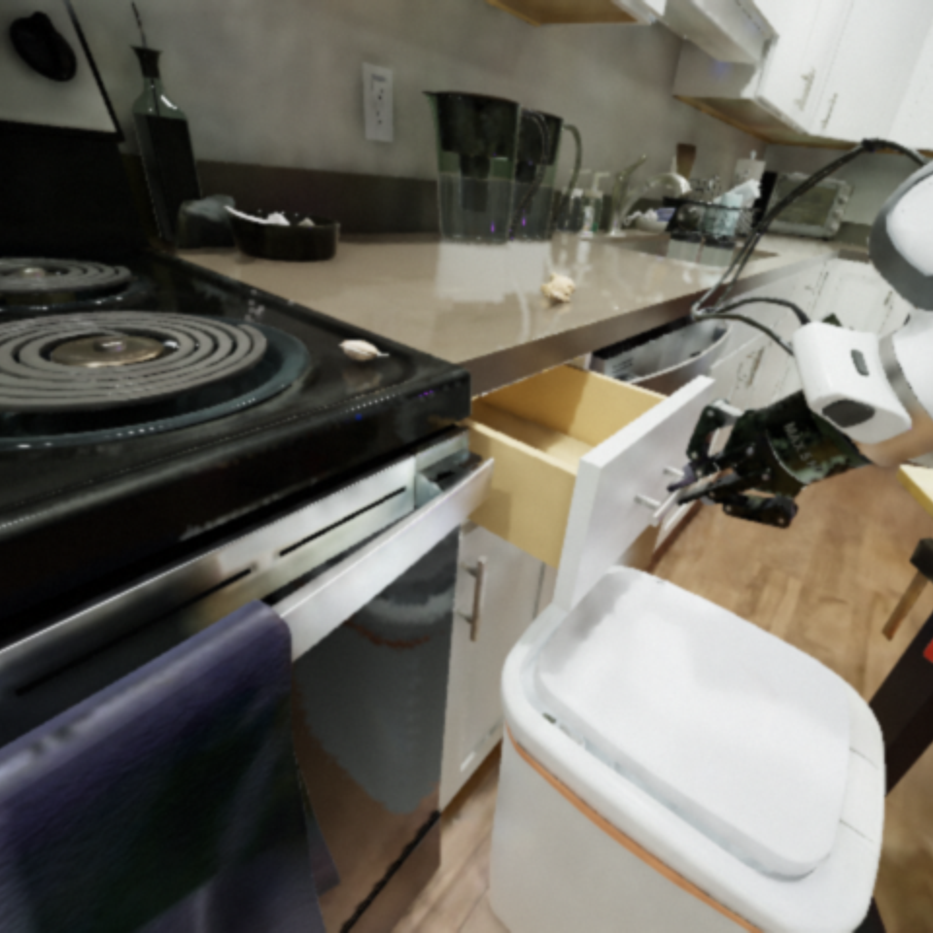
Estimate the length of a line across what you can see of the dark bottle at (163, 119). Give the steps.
Actual span ≈ 6.8 cm
Opposite edges: (134, 126), (186, 114)
Apparent span = √((186 − 134)² + (126 − 114)²) = 53 px
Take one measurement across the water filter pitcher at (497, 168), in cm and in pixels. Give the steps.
Actual span ≈ 22.7 cm
Opposite edges: (437, 168), (546, 168)
Apparent span = 546 − 437 = 109 px
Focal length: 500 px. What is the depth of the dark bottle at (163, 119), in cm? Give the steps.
Distance = focal length × actual span / apparent span = 500 × 6.8 / 53 = 64.2 cm
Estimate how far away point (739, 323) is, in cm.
128.7
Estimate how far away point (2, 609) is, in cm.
20.5
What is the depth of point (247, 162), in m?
0.801
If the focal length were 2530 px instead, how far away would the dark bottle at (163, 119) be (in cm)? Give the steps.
Distance = focal length × actual span / apparent span = 2530 × 6.8 / 53 = 324.6 cm
